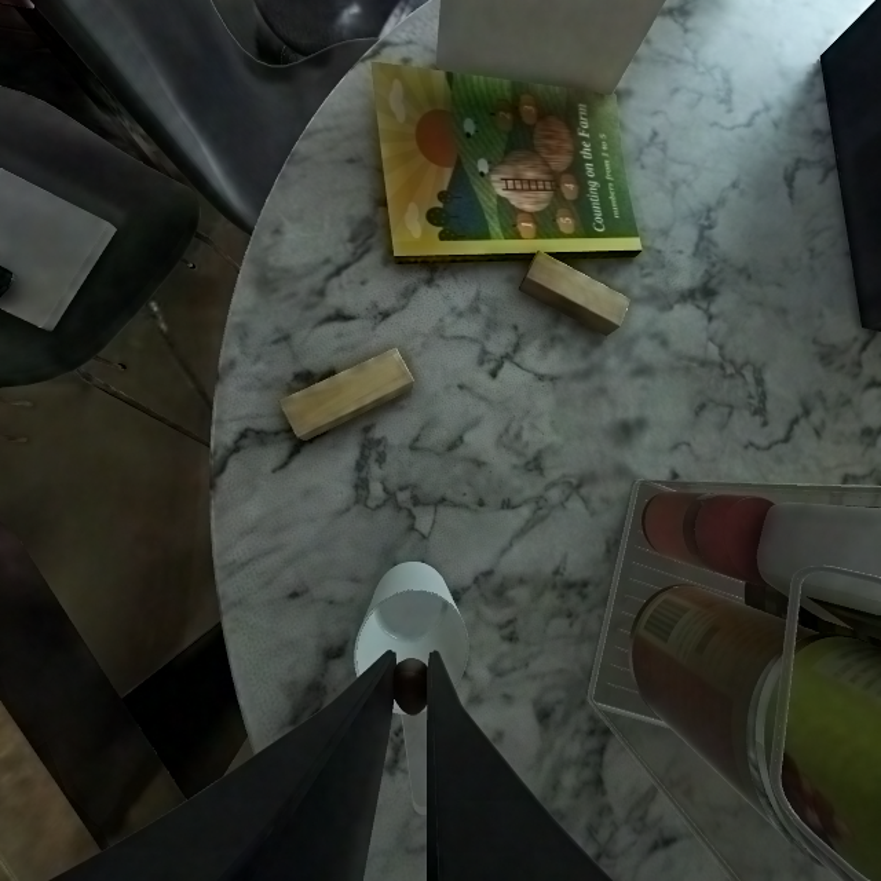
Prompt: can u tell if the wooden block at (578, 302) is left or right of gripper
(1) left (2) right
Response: 2

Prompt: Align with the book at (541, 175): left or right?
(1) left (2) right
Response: 2

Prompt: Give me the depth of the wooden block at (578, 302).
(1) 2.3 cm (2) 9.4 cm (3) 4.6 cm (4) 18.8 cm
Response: 4

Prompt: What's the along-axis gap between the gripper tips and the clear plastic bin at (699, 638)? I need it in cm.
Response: 2.9 cm

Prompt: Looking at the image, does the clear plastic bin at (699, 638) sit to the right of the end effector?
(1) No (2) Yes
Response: 2

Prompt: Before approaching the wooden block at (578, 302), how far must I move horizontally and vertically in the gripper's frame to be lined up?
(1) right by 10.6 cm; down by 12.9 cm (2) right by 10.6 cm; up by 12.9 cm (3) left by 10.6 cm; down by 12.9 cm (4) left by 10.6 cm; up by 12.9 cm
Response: 2

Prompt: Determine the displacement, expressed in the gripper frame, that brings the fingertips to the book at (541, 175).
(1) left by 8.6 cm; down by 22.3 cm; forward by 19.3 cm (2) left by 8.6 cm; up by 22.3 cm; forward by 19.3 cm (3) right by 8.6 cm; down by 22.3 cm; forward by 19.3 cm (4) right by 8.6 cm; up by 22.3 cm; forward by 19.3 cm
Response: 4

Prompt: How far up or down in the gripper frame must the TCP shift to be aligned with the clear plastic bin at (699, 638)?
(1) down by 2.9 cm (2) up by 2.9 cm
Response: 1

